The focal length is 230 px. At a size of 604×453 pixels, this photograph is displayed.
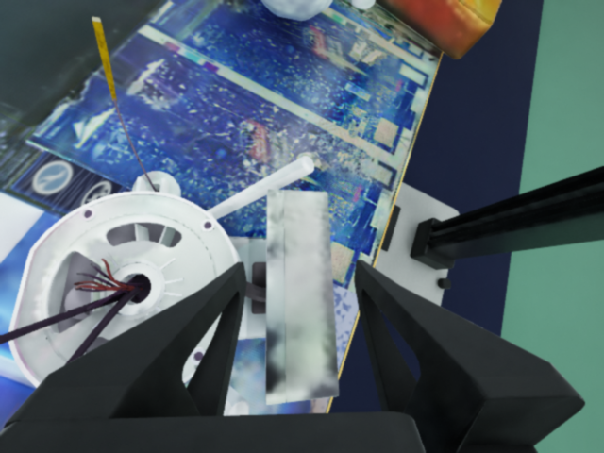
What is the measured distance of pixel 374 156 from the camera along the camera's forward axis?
1.021ft

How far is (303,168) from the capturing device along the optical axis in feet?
0.420

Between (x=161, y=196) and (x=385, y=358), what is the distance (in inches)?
6.06

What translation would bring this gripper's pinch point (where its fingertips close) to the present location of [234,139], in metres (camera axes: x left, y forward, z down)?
(0.080, 0.157, -0.127)

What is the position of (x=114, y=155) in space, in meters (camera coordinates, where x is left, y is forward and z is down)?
(0.198, 0.245, -0.075)

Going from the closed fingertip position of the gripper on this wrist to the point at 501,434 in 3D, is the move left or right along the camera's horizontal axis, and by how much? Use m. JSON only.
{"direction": "right", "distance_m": 0.043}

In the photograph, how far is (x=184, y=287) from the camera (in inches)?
5.46

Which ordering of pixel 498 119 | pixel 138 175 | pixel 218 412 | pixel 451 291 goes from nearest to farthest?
pixel 218 412
pixel 138 175
pixel 451 291
pixel 498 119

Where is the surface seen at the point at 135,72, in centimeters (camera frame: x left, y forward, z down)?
(19.6, 27.2, -18.2)

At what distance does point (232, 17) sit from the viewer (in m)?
0.320

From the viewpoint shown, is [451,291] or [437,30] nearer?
[437,30]

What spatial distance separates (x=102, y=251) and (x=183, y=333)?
0.116 metres

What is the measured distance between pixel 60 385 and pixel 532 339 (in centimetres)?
170.2

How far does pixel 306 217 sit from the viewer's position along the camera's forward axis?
123mm

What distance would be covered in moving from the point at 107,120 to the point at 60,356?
0.792ft

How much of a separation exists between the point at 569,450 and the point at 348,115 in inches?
70.20

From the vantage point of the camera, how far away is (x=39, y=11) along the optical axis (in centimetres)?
26.7

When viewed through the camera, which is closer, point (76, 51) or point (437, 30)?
point (76, 51)

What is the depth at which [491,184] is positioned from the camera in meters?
1.332

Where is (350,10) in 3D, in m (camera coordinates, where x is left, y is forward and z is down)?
(-0.078, 0.371, -0.346)

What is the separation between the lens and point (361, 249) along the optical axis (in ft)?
0.901

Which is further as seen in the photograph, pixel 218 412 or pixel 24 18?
pixel 24 18

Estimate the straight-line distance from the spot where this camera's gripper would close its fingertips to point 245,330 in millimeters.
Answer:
106

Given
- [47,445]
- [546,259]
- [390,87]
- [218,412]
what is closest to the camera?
[47,445]

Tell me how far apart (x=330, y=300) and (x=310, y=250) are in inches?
1.05

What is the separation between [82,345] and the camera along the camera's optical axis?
0.360ft

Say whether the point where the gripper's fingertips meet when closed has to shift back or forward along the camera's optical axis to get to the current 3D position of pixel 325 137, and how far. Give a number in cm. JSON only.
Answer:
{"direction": "forward", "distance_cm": 18.3}
